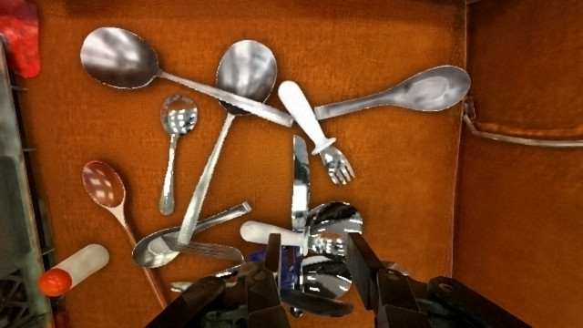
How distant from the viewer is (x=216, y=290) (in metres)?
0.079

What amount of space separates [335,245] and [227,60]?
0.753ft

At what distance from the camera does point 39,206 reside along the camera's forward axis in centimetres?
26.3

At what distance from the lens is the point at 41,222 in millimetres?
266

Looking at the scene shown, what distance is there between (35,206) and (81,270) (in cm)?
10.7

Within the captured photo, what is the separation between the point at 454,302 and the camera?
74 mm

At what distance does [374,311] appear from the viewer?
9.2 centimetres

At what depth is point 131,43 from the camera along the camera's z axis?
230 mm

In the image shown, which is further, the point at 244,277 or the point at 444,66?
the point at 444,66

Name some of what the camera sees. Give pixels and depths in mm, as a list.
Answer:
- table knife [301,208]: 246 mm
- metal spoon [446,92]: 232 mm
- serving spoon [114,48]: 231 mm
- wooden spoon [115,201]: 253 mm
- thin beige cable [469,124]: 246 mm

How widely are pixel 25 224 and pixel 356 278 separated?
0.371m

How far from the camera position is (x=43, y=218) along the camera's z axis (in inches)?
10.47

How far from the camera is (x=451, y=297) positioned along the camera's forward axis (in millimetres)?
76

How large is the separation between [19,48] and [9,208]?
0.581 feet

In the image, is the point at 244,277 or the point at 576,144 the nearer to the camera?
the point at 244,277

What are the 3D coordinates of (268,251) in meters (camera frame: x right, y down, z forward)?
(-0.012, 0.046, 0.110)

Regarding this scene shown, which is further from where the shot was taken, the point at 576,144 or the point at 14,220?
the point at 14,220

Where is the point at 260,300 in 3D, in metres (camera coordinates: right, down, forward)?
(-0.011, 0.049, 0.075)
